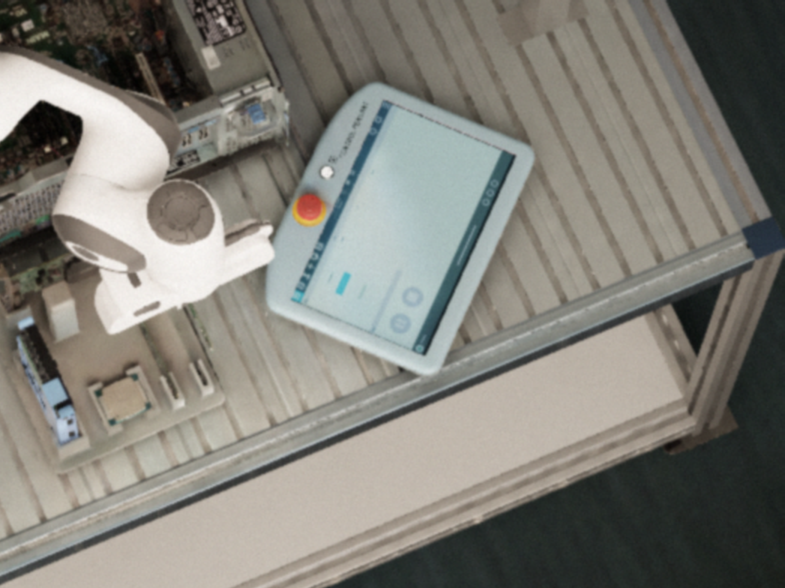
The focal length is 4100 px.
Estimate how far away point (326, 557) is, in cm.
527.7
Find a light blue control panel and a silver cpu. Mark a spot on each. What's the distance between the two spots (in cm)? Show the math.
Light blue control panel: pixel (368, 245), depth ≈ 463.4 cm
Silver cpu: pixel (125, 392), depth ≈ 460.7 cm
Offset across the image ≈ 32.1 cm
Depth offset = 463.4 - 460.7 = 2.7 cm
Total distance = √(offset across the image² + depth offset²) = √(32.1² + 2.7²) = 32.2 cm
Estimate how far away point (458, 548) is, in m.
5.432
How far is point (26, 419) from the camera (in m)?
4.623
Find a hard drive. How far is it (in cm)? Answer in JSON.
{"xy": [29, 350], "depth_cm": 448.2}
